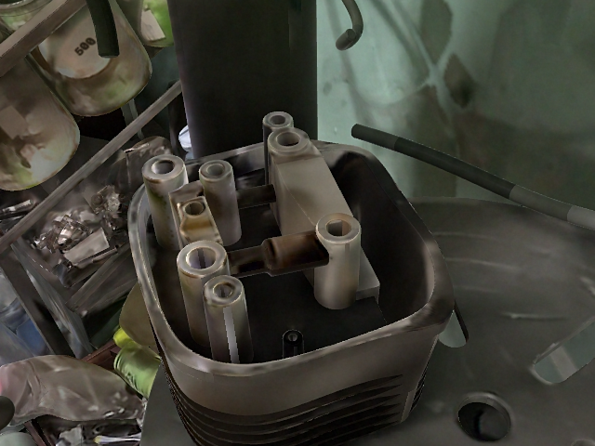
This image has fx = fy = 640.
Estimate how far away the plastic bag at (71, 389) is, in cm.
74.8
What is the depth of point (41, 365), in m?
0.74
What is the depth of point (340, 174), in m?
0.29
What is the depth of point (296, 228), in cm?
23.9
